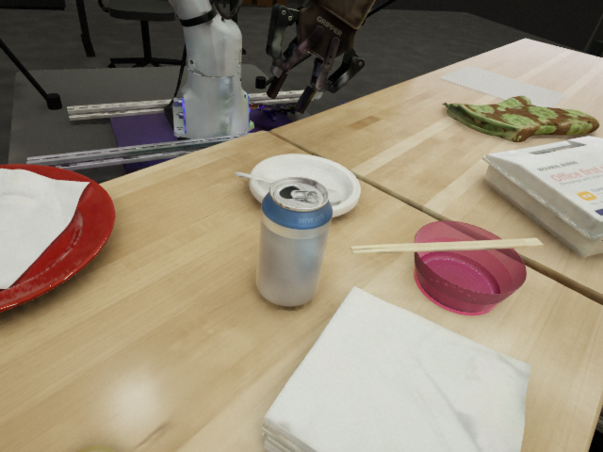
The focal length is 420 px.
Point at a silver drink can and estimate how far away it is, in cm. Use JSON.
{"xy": [282, 217], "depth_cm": 36.0}
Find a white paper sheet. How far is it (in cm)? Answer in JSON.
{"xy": [507, 85], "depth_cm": 114.8}
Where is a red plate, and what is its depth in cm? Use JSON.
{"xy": [82, 246], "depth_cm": 43.5}
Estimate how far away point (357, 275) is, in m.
0.478
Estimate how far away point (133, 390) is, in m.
0.339
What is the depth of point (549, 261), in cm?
54.1
